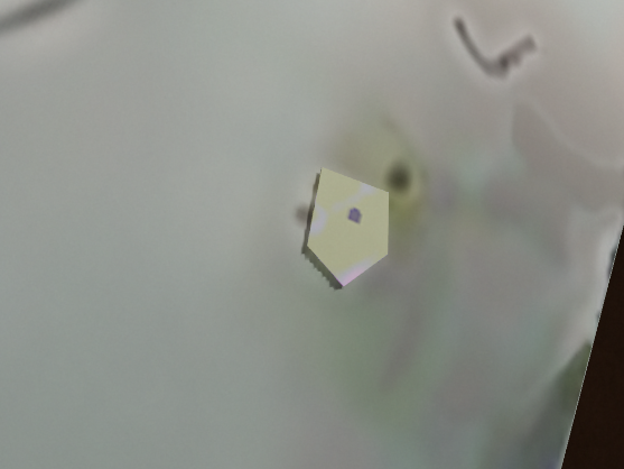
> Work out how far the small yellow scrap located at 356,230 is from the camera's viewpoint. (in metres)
0.10
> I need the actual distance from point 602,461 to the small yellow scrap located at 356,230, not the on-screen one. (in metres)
1.57
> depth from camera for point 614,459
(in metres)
1.25
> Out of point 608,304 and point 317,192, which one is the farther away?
point 608,304
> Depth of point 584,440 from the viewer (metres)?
1.21
